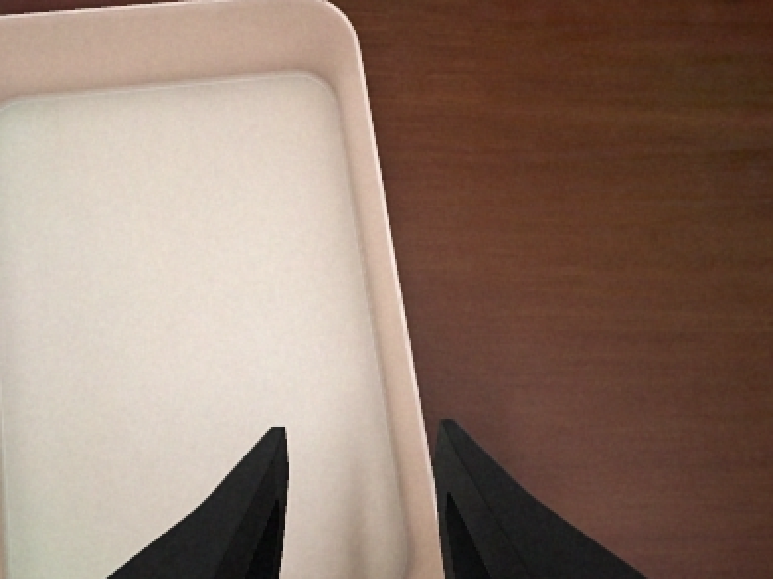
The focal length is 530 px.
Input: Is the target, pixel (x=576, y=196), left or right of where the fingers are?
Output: Right
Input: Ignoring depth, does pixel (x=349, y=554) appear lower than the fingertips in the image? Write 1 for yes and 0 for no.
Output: 1
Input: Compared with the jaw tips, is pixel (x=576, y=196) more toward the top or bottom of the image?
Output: Top
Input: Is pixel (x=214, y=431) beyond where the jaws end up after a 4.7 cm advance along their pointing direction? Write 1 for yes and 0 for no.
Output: 1
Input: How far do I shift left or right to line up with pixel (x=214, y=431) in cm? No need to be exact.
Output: 6 cm left
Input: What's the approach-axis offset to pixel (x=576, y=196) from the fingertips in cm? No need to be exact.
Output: 17 cm
